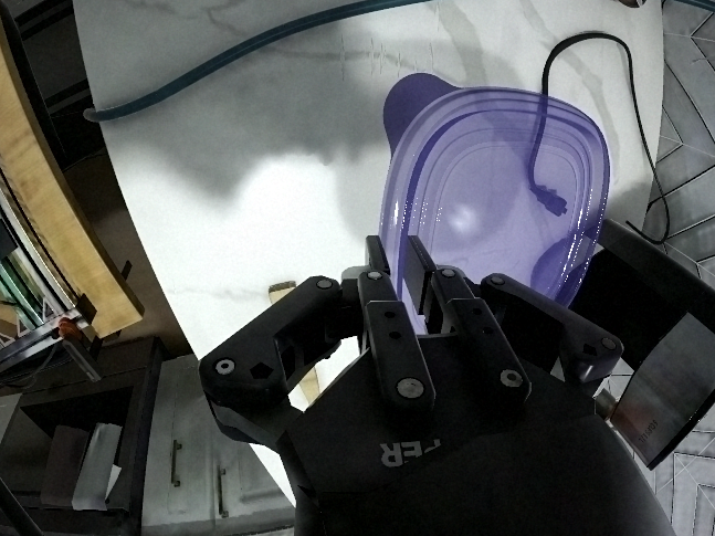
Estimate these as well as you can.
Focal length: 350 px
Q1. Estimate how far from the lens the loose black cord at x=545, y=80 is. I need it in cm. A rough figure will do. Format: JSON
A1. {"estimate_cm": 26}

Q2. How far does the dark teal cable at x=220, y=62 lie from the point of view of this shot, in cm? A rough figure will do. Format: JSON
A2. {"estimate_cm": 17}

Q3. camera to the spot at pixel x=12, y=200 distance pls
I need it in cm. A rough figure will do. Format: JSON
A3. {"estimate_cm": 30}

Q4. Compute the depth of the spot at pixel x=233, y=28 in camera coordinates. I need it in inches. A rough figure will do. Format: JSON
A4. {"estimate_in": 7}

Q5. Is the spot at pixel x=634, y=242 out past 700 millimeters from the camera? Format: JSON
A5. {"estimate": false}

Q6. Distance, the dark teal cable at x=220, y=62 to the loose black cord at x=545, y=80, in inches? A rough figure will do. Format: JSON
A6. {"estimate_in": 11}

